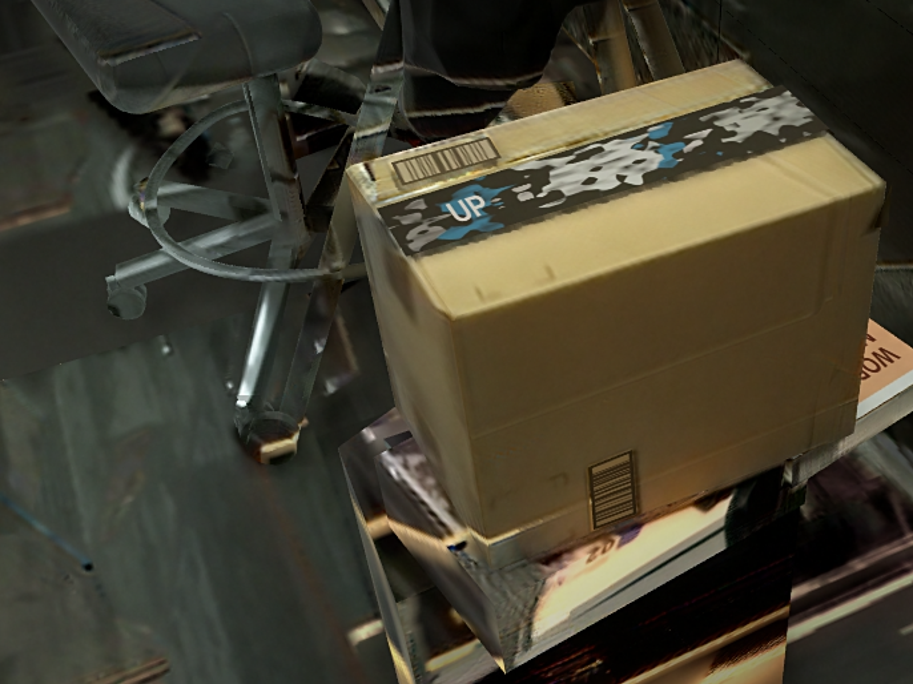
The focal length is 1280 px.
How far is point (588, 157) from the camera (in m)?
0.944
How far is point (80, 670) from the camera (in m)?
1.625
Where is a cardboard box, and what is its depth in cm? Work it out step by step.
Pixel: (647, 375)
Endpoints: (390, 376), (878, 241)
Apparent span = sqrt((878 - 390)^2 + (376 - 241)^2) = 506 px
Real span ≈ 39.1 cm
Depth = focal length * real span / apparent span = 1280 * 39.1 / 506 = 98.9 cm
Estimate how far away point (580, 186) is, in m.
0.915
